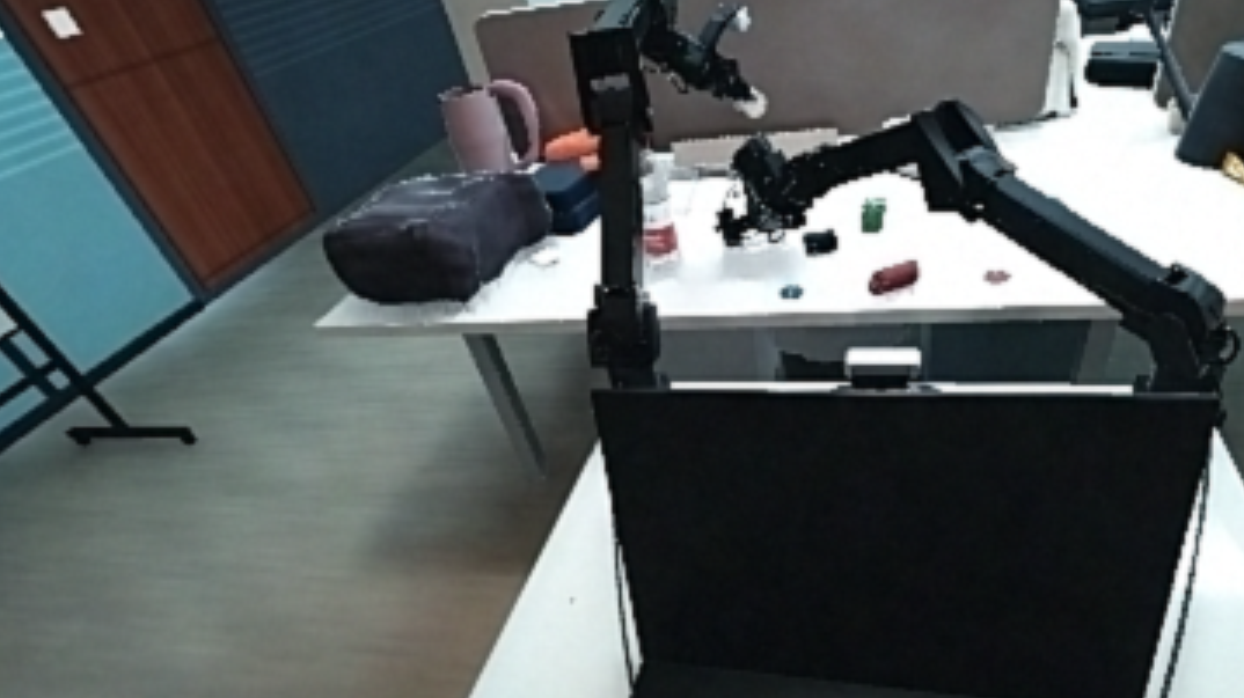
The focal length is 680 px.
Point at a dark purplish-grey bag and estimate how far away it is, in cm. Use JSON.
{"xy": [422, 227], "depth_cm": 108.8}
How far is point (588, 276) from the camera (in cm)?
120.1
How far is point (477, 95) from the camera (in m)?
1.486
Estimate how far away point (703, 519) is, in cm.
49.3
